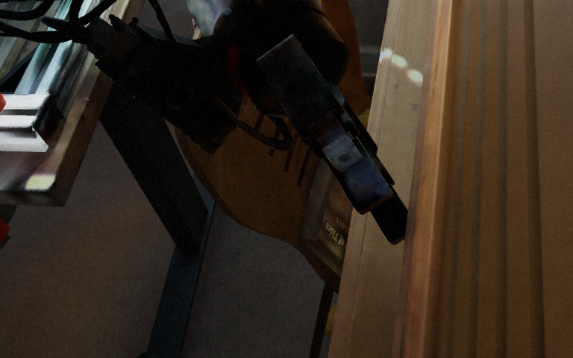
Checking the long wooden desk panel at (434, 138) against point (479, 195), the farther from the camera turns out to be the long wooden desk panel at (434, 138).
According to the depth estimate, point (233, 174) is 633 mm from the camera.
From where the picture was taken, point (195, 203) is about 1201 mm away.
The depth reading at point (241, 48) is 399 mm.
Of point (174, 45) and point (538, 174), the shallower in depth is point (538, 174).
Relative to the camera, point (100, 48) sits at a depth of 357 mm.
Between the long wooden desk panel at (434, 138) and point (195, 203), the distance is 877 mm.
